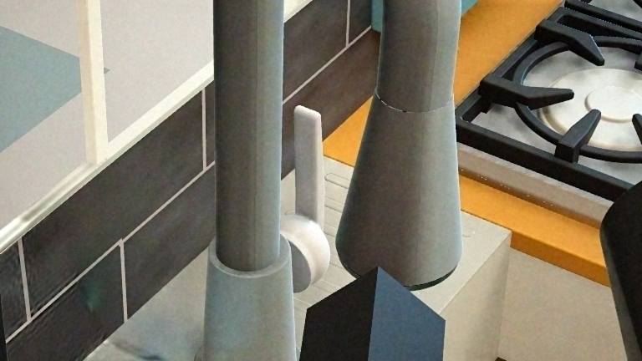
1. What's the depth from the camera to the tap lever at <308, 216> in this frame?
about 77.1 cm
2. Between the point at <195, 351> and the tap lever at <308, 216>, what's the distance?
about 8.2 cm
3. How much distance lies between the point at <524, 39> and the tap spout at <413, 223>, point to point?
about 37.7 cm
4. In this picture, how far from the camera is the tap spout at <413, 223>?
about 62.7 cm
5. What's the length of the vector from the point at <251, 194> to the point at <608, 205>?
about 23.7 cm
